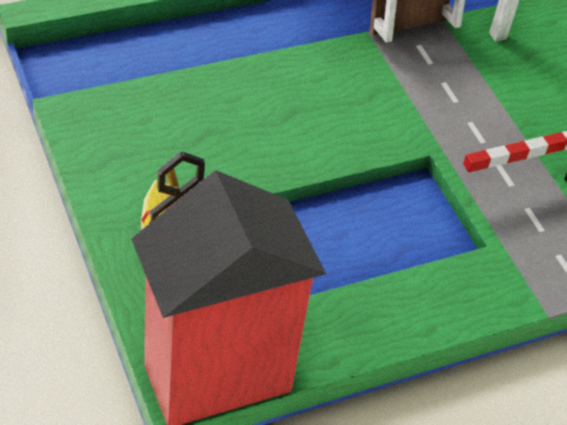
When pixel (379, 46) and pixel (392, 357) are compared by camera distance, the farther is pixel (379, 46).
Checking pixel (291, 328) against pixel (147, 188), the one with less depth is pixel (291, 328).
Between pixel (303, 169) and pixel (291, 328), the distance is 182mm.
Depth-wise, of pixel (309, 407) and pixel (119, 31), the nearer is pixel (309, 407).
